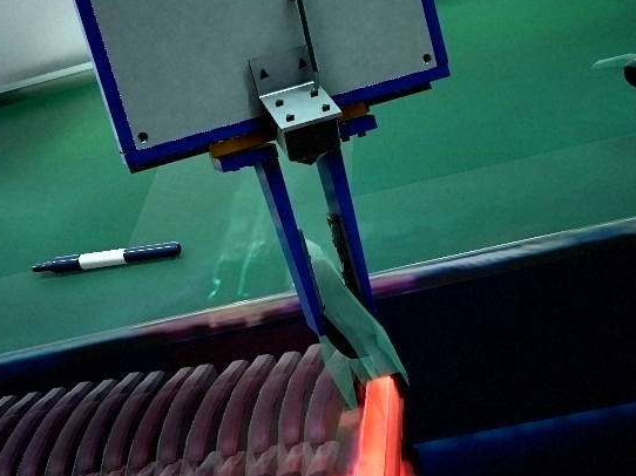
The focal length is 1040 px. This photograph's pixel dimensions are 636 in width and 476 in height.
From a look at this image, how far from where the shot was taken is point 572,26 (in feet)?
3.467

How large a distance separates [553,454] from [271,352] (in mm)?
659

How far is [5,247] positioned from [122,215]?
114 mm

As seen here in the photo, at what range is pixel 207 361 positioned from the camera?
117.5 cm

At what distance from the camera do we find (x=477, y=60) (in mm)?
1049

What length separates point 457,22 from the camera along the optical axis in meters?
1.159

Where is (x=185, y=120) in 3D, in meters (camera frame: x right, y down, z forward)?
(-0.057, -0.051, 0.456)

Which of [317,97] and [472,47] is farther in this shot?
[472,47]

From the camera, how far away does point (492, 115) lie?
928 mm

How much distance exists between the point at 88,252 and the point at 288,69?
0.499 metres

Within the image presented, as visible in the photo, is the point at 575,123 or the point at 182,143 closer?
the point at 182,143

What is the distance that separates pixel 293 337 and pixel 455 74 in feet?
1.145

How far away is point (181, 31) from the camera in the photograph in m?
0.452

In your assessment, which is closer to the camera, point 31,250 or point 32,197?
point 31,250

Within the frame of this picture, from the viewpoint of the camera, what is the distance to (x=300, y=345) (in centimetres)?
115.2

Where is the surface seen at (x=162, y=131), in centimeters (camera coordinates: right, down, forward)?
(-6.7, -4.6, 45.5)

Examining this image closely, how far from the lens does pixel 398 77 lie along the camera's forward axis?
1.559ft
